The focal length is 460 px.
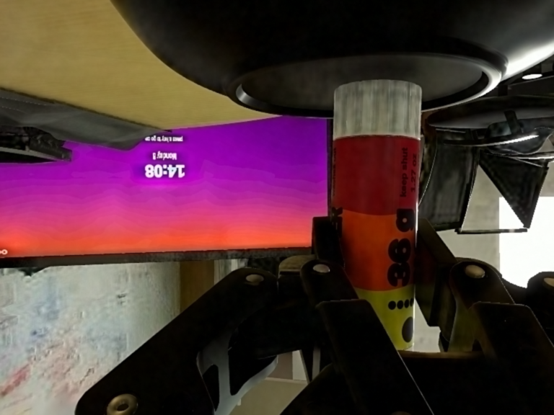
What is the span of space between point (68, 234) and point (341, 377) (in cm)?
69.1

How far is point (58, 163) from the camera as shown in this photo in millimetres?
686

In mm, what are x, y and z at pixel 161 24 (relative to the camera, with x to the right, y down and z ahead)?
(-34, -54, 134)

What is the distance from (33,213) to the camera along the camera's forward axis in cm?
68.0

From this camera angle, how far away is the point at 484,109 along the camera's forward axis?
1.768 m

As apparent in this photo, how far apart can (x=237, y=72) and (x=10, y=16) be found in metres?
0.177

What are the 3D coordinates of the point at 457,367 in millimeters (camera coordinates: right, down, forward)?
(36, 32, 91)

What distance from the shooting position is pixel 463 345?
0.358 ft

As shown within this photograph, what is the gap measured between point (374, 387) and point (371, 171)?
0.080m

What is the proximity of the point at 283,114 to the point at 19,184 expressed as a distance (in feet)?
1.994

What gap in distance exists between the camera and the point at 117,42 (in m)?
0.284

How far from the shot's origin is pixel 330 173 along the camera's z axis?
30.50 inches

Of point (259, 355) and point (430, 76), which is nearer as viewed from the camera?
point (259, 355)

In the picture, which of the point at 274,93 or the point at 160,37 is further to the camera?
the point at 274,93

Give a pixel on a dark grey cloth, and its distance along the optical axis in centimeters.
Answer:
(20, 107), 42.7 centimeters

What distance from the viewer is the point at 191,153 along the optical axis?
0.727 meters

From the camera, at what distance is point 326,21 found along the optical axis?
0.114m

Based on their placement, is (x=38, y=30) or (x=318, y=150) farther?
(x=318, y=150)
